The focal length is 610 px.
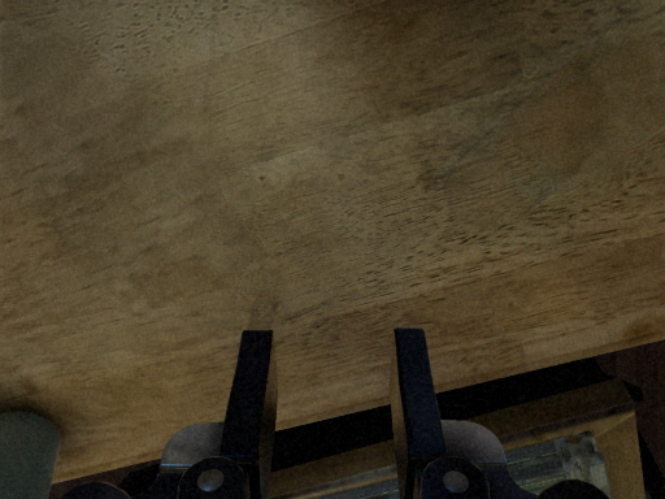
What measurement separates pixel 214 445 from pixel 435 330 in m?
0.33

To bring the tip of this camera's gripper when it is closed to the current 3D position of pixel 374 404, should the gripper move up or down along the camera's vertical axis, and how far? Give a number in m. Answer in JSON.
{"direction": "down", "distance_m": 0.096}

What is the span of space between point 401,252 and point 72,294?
0.22 meters

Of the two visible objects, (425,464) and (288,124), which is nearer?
(425,464)

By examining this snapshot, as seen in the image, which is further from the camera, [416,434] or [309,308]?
[309,308]

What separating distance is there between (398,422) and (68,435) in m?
0.44

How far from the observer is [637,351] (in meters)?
1.74

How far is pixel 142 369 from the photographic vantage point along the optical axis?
451 mm

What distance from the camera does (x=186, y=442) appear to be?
0.395 ft

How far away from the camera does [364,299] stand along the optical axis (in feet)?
1.37

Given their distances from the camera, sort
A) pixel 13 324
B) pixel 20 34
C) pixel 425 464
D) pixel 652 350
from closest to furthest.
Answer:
pixel 425 464 → pixel 20 34 → pixel 13 324 → pixel 652 350

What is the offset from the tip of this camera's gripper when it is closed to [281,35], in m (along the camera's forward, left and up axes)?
(0.164, 0.027, 0.137)

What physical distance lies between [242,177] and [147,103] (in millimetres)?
67

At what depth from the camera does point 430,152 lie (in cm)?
35.7

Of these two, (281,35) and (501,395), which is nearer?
(281,35)

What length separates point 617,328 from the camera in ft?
1.45

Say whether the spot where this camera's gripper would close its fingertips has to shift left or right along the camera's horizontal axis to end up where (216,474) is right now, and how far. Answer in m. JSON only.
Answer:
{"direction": "left", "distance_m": 0.021}

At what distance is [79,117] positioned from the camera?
0.34 m

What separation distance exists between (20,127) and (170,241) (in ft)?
0.35

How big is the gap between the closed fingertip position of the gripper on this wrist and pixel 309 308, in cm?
27.1

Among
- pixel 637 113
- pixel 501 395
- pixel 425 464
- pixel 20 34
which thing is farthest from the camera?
pixel 501 395

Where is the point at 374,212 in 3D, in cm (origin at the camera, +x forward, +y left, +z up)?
(37.9, -2.6, 2.3)

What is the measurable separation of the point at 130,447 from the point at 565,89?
42.0cm

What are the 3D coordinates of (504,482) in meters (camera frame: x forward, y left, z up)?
(0.113, -0.032, -0.043)

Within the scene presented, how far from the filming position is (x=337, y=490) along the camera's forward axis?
652 millimetres

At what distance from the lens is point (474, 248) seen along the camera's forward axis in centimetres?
39.7

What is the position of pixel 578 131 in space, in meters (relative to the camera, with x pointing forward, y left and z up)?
(0.352, -0.142, 0.068)
